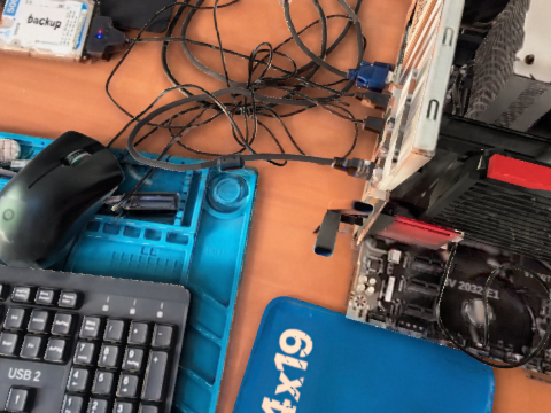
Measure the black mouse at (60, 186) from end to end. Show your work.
True size ≈ 12.4 cm
Endpoints: (4, 261), (96, 139)
Size in pixels = √((96 − 4)² + (261 − 139)²) = 153 px
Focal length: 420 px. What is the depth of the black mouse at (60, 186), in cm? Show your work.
Depth = focal length × true size / size in pixels = 420 × 12.4 / 153 = 34.0 cm
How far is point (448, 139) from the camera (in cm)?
26.9
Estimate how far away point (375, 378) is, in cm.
33.7
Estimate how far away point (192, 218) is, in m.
0.372
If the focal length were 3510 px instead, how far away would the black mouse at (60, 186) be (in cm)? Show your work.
Depth = focal length × true size / size in pixels = 3510 × 12.4 / 153 = 284.5 cm
